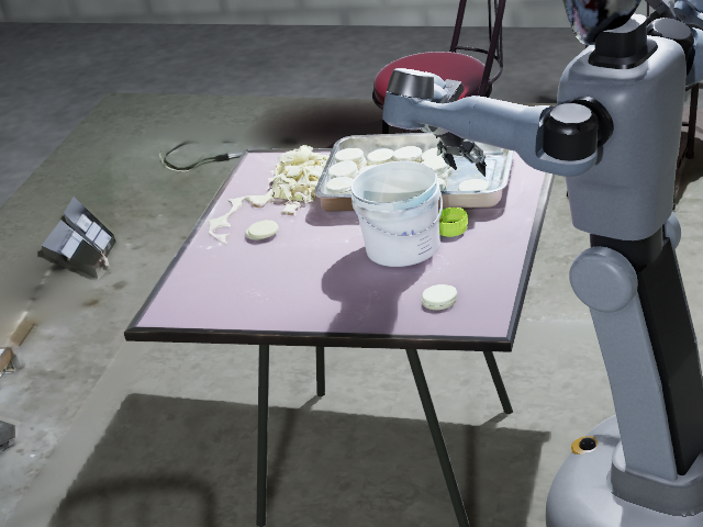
Prompt: For this image, determine the depth of the pale dough offcut strip located at 269,198.
A: 337 cm B: 160 cm C: 1505 cm D: 712 cm
Response: A: 337 cm

Prompt: What's the z-distance of the white bucket located at 405,237 from the camera?
A: 296 cm B: 66 cm C: 140 cm
Response: A: 296 cm

Prompt: What's the camera depth reading for the spot at 536,434?
A: 742 cm B: 362 cm C: 1523 cm
Response: B: 362 cm

Prompt: How far is the pale dough offcut strip located at 269,198 from the pale dough round located at 258,233?
A: 38 cm B: 19 cm
Response: B: 19 cm

Prompt: Distance of the pale dough round located at 258,233 from the lens?
A: 321 cm B: 690 cm C: 70 cm D: 150 cm
Response: A: 321 cm

Prompt: If I'm looking through this camera, how far away is the spot at 603,428?
A: 322 cm B: 574 cm
Response: A: 322 cm

Prompt: Could you estimate how far the spot at 313,369 is from the camera?
A: 397 cm B: 251 cm
Response: A: 397 cm

